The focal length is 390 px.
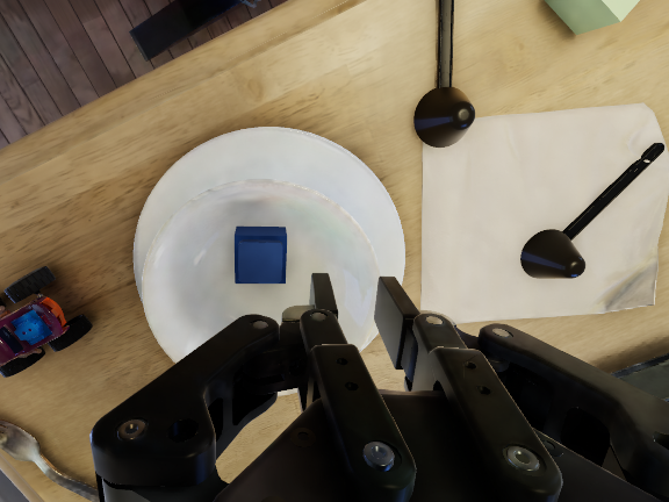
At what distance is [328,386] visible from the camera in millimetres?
85

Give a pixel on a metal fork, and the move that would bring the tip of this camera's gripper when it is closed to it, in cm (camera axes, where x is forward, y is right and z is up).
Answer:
(30, 445), offset (10.9, -24.0, -13.1)

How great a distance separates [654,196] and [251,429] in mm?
332

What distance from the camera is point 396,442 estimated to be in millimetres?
72

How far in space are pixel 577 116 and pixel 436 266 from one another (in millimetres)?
128

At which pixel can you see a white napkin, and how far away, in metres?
[489,172], 0.270 metres

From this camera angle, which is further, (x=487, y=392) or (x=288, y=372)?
(x=288, y=372)

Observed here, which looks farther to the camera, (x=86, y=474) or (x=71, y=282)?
(x=86, y=474)

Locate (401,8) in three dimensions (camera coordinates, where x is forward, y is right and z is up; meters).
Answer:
(0.234, 0.037, 0.140)

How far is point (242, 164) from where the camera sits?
0.232m

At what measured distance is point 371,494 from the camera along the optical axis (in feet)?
0.212

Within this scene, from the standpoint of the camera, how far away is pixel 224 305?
0.870 feet

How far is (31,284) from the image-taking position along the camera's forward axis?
224 millimetres

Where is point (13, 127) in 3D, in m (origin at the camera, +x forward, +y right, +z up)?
(0.991, -0.882, 0.340)

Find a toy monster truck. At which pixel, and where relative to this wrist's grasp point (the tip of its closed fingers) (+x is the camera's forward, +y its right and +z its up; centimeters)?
(9, 331), offset (4.0, -19.6, -2.8)

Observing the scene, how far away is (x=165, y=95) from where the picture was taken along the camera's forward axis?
0.228m

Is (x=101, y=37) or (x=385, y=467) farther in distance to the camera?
(x=101, y=37)

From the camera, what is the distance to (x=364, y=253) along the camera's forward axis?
228 mm

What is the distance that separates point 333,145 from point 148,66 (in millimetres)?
1011

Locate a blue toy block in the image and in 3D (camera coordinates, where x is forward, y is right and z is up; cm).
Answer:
(265, 249), at (23.3, -4.2, 0.1)

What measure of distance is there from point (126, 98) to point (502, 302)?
11.34 inches
